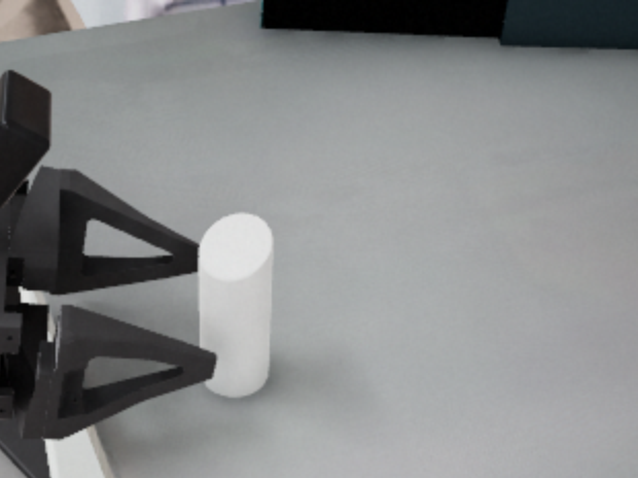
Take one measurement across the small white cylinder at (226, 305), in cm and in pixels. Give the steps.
Real span ≈ 3.4 cm
Edges: (199, 305), (271, 305)
Apparent span = 271 − 199 = 72 px
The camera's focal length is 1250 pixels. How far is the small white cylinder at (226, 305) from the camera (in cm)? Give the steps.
Distance from the camera = focal length × real span / apparent span = 1250 × 3.4 / 72 = 59.0 cm
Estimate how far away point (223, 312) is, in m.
0.58
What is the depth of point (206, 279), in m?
0.57
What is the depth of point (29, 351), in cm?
57.3
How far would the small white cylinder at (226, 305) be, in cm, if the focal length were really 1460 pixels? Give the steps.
Distance from the camera = focal length × real span / apparent span = 1460 × 3.4 / 72 = 68.9 cm
